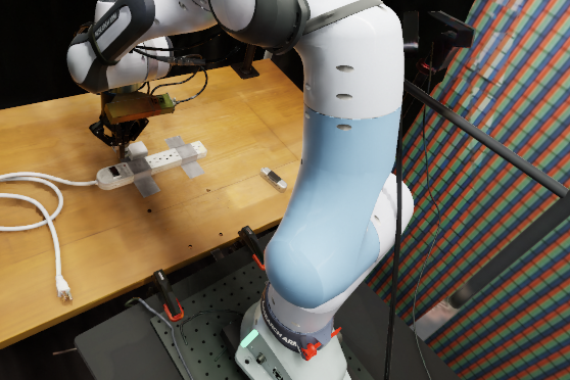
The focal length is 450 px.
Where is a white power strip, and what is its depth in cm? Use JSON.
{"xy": [103, 181], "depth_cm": 104.7}
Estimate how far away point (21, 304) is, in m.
0.838
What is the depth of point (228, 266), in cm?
97.8
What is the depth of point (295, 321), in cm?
68.1
